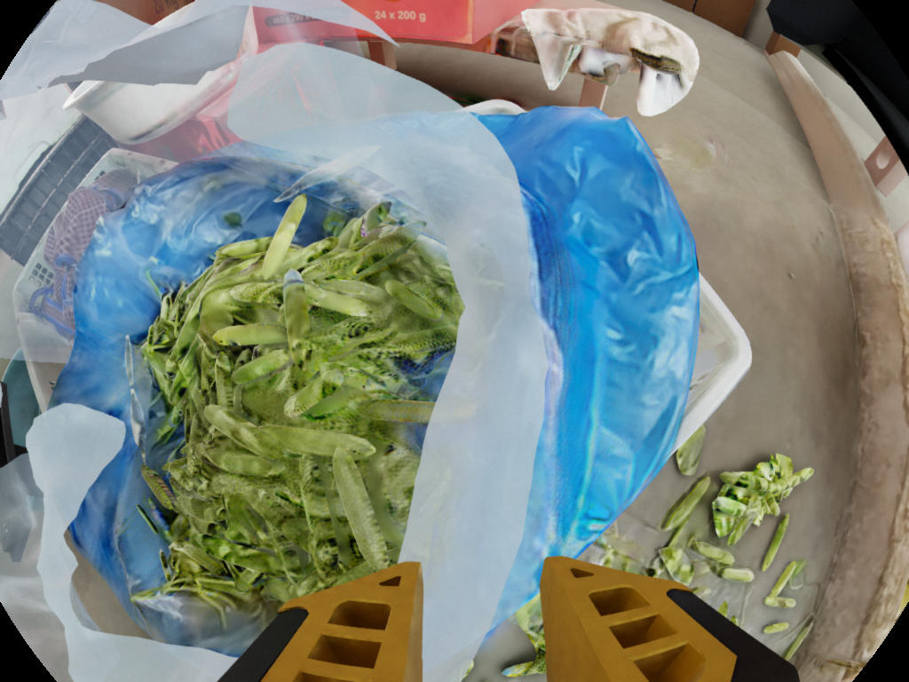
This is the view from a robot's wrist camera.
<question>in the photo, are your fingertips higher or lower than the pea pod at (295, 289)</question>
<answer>Lower.</answer>
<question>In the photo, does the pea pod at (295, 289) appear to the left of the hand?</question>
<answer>Yep.</answer>
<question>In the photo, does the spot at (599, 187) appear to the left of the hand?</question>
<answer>Nope.</answer>
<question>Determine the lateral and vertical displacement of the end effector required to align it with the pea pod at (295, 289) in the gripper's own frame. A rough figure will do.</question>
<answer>10 cm left; 6 cm up.</answer>
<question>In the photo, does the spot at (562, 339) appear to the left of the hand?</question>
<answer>Nope.</answer>
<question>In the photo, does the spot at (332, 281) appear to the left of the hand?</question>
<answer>Yep.</answer>
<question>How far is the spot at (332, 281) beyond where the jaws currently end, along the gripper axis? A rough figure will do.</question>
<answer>16 cm.</answer>
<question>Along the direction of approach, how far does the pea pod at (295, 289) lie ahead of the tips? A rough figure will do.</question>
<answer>13 cm.</answer>
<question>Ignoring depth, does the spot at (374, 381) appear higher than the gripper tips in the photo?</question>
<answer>Yep.</answer>
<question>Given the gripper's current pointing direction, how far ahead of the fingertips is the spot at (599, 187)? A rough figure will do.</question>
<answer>16 cm.</answer>
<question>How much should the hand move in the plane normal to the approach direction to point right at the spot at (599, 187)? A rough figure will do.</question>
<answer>9 cm right; 12 cm up.</answer>
